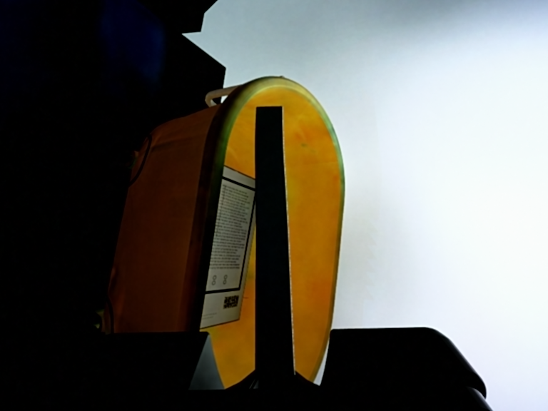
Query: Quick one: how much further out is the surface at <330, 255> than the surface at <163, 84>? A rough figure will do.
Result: About 4 cm
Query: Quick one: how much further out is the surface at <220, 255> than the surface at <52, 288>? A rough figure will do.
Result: About 9 cm
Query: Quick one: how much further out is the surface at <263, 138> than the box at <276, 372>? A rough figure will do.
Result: About 5 cm
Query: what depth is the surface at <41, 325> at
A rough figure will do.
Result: About 21 cm
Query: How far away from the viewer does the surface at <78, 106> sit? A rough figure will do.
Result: About 22 cm
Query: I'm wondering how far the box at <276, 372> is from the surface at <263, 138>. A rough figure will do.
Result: About 12 cm
